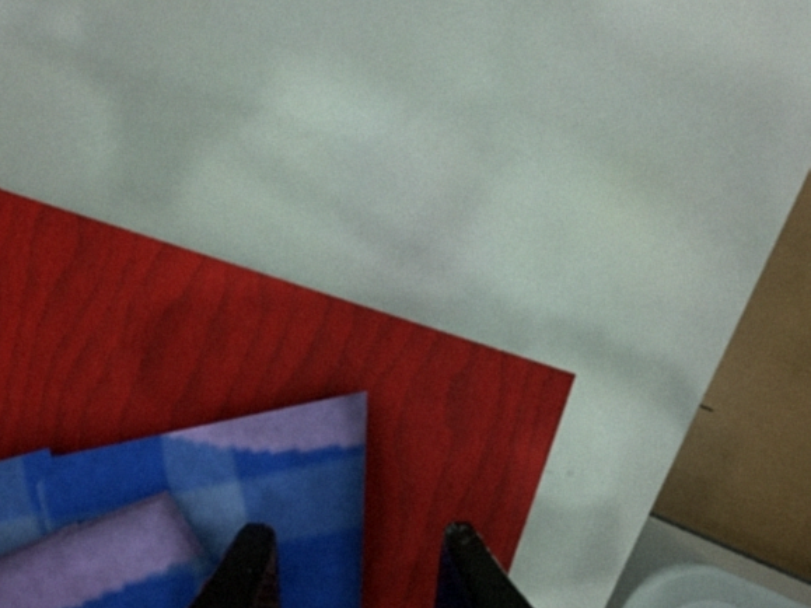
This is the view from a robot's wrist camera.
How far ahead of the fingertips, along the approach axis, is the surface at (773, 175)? around 13.0 centimetres
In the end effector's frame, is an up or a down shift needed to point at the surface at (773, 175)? up
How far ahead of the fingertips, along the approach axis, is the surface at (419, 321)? around 11.2 centimetres
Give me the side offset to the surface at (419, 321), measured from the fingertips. right 1.8 centimetres
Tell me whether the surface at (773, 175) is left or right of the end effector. right
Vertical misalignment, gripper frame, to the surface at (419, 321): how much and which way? up 0.2 centimetres
